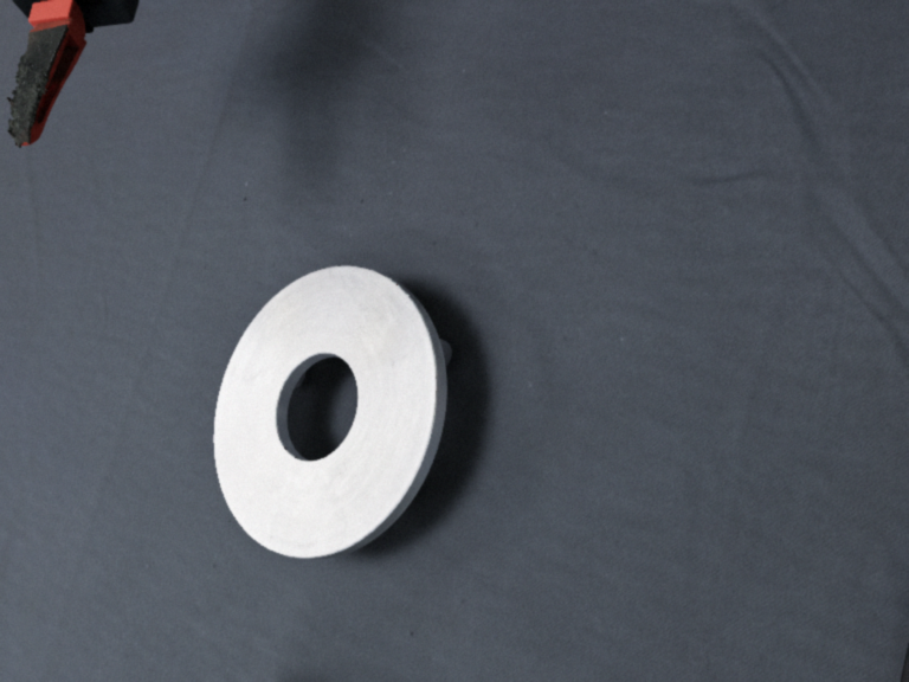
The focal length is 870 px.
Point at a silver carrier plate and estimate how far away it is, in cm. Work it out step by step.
Position in the image: (288, 499)
Edge pixels: (283, 555), (377, 272)
Apparent span = √((377 − 283)² + (555 − 272)²) = 298 px
True span ≈ 13.5 cm
Depth = focal length × true span ÷ apparent span = 870 × 13.5 ÷ 298 = 39.4 cm
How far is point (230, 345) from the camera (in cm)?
50.1
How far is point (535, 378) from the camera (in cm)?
38.2
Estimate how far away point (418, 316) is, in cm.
38.3
